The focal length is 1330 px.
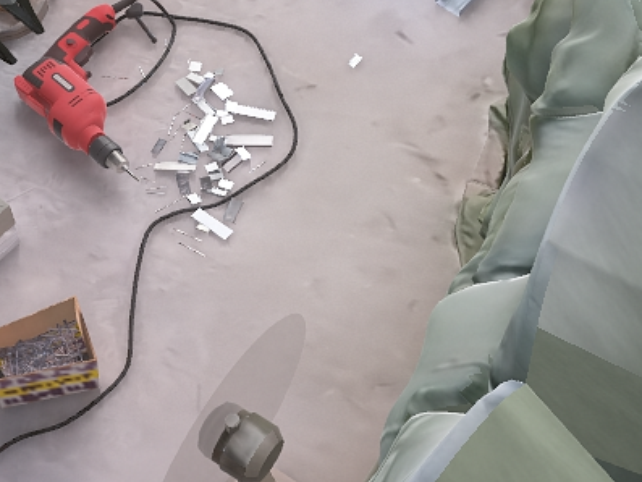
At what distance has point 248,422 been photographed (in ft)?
4.809

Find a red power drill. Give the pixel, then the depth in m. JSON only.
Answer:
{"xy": [65, 84], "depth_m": 1.945}

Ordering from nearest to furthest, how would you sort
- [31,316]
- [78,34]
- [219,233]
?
1. [31,316]
2. [219,233]
3. [78,34]

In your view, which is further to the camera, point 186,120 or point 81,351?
point 186,120

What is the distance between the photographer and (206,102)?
2013 millimetres

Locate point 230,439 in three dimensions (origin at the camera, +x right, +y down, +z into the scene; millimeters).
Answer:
(-99, 216, 1457)

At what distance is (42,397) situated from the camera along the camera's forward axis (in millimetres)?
1755

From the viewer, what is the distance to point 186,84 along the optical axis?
2.025 metres

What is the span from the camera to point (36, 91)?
196.2 cm

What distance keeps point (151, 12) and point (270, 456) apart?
0.883 metres

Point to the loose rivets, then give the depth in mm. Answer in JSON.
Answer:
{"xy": [36, 366], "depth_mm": 1753}

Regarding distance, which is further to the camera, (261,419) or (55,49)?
(55,49)

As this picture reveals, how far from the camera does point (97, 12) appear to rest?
6.683 feet

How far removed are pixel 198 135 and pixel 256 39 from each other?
7.93 inches

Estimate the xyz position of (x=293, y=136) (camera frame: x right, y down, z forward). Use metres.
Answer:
(-0.041, -0.156, 1.984)

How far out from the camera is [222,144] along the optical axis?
196.5 centimetres

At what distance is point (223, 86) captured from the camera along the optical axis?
2.032 metres

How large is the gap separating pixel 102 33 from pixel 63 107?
0.182m

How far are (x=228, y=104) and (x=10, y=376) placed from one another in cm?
53.6
